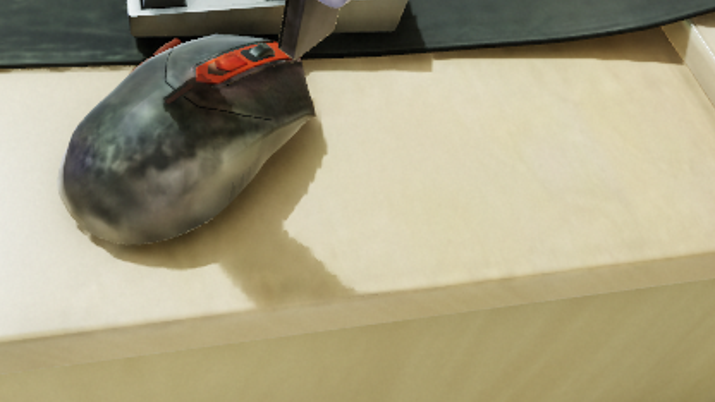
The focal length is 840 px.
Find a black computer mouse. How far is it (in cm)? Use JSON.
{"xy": [253, 95], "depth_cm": 33.9}
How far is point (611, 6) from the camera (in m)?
0.443
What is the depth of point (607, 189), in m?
0.379
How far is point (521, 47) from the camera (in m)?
0.432
